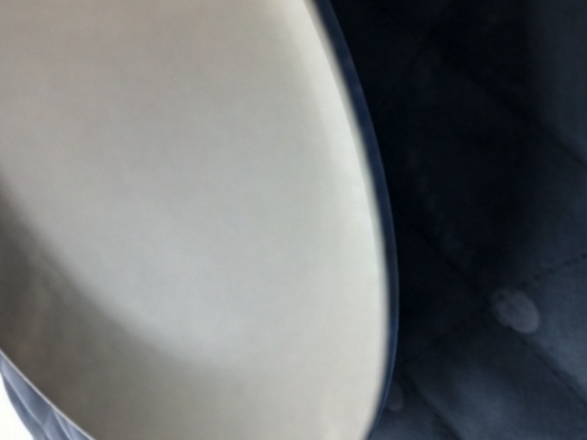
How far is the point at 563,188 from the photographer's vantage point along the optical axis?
10.5 cm

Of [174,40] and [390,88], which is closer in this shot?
[390,88]

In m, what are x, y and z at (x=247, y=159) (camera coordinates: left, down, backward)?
(0.009, -0.012, -0.144)

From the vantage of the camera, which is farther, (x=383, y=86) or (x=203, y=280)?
(x=203, y=280)

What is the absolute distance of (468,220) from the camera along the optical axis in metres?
0.119

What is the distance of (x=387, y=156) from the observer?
0.124m

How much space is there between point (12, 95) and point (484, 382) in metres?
0.146

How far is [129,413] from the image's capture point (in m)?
0.209

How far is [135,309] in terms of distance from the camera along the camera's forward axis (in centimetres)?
20.7

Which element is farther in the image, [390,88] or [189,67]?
[189,67]

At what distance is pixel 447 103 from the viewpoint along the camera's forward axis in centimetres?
11.1

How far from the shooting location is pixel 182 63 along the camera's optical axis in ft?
0.471

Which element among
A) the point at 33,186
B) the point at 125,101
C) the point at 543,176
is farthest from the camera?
the point at 33,186

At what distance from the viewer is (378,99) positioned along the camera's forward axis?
0.121 meters

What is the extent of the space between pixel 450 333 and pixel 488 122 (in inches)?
1.85

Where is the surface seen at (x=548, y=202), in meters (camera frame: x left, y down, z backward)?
(-0.040, -0.003, -0.108)

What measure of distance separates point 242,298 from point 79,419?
0.278ft

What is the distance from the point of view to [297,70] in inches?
4.75

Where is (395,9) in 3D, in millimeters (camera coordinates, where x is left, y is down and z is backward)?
(-16, -33, -110)

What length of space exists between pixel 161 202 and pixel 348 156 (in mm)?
80

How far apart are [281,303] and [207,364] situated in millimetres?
44

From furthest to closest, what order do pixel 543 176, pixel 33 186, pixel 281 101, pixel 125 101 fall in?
pixel 33 186 > pixel 125 101 > pixel 281 101 > pixel 543 176

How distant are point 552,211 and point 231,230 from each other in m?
0.075
